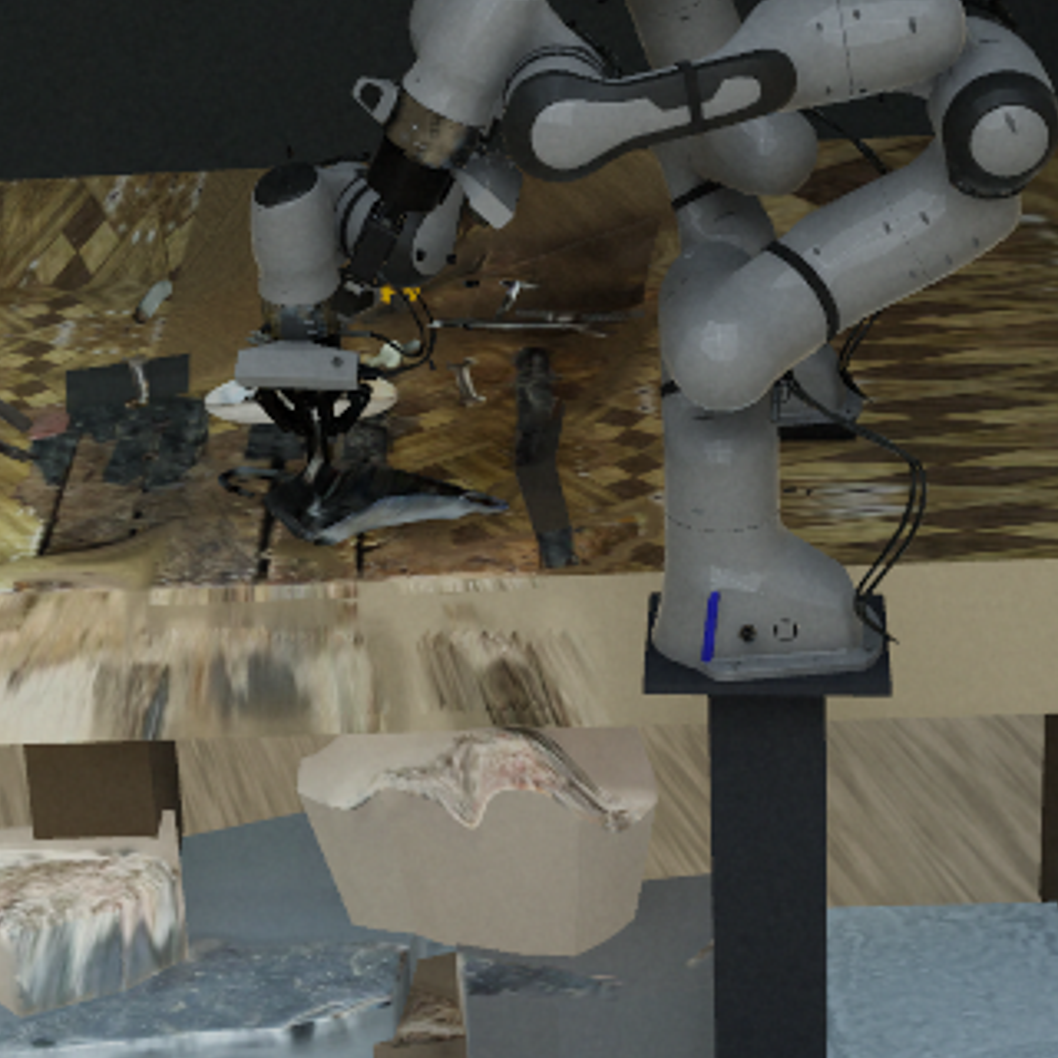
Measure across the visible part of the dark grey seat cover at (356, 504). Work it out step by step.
Real span ≈ 27.4 cm
Endpoints: (265, 504), (509, 504)
Span in the image = 509 − 265 = 244 px
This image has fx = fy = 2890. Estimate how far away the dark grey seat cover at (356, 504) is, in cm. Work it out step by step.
Depth = focal length × real span / span in the image = 2890 × 27.4 / 244 = 324.5 cm
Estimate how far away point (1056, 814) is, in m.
3.390
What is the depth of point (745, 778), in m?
2.865
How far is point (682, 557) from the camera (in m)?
2.806
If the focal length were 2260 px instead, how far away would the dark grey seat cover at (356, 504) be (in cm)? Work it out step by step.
Depth = focal length × real span / span in the image = 2260 × 27.4 / 244 = 253.8 cm
